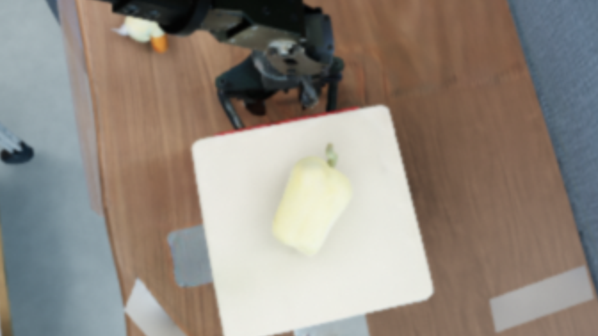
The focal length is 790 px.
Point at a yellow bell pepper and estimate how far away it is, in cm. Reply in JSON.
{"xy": [317, 185], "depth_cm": 53.7}
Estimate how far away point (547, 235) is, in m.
0.691
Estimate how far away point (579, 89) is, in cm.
64.8
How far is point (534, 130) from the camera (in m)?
0.718
